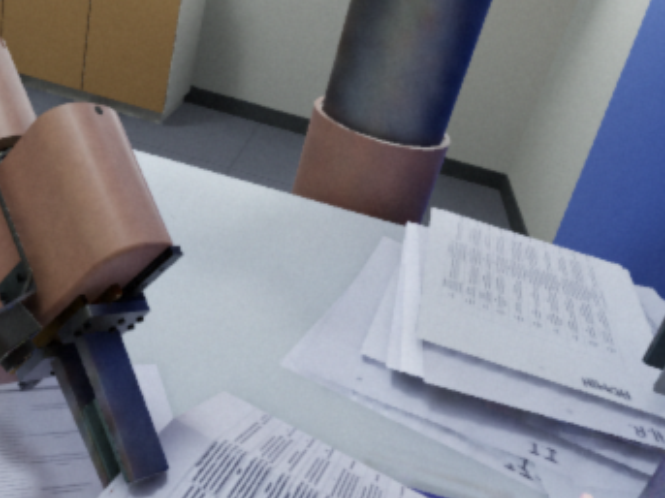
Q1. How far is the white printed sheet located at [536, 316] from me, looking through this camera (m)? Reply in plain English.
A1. From the viewpoint of this photo, the white printed sheet located at [536, 316] is 0.641 m away.

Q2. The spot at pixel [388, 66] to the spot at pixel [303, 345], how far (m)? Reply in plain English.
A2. As the crow flies, the spot at pixel [388, 66] to the spot at pixel [303, 345] is 0.373 m.

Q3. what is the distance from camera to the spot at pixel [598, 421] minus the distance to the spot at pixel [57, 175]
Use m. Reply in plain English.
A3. Behind the spot at pixel [57, 175], at a greater camera distance, sits the spot at pixel [598, 421], by 0.205 m.

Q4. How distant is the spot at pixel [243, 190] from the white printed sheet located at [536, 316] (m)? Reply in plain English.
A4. The distance separating the white printed sheet located at [536, 316] and the spot at pixel [243, 190] is roughly 0.347 m.

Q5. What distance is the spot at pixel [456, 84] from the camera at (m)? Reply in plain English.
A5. Relative to the camera, the spot at pixel [456, 84] sits at a depth of 0.841 m.

